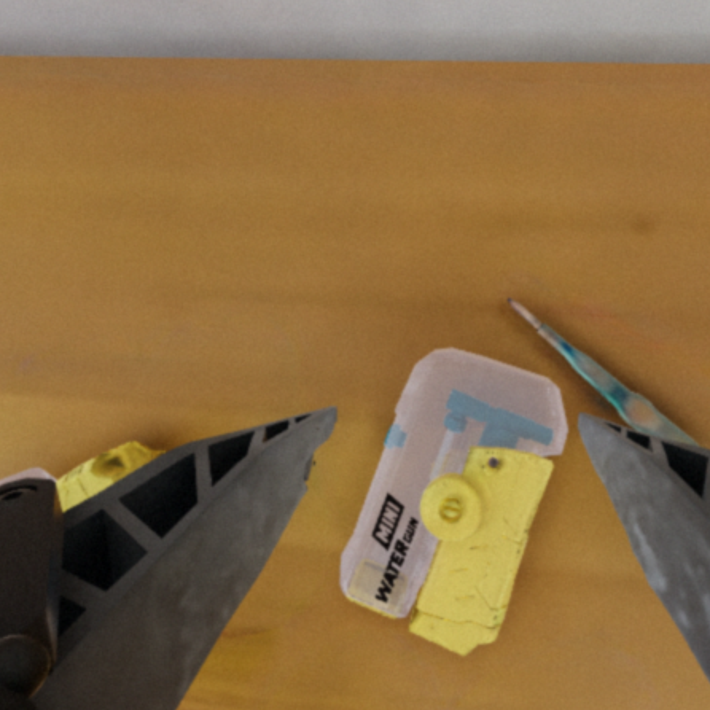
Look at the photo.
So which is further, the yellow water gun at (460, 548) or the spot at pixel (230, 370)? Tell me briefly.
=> The spot at pixel (230, 370) is further.
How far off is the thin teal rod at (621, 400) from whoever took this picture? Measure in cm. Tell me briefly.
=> Its depth is about 13.4 cm.
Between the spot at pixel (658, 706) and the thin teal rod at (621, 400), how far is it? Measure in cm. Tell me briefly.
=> About 11.9 cm.
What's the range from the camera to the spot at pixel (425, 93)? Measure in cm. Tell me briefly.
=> Approximately 15.0 cm.
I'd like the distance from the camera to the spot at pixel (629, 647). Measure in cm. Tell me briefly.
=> It's about 15.5 cm away.
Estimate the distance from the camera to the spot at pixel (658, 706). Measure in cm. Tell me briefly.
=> The spot at pixel (658, 706) sits about 15.4 cm away.
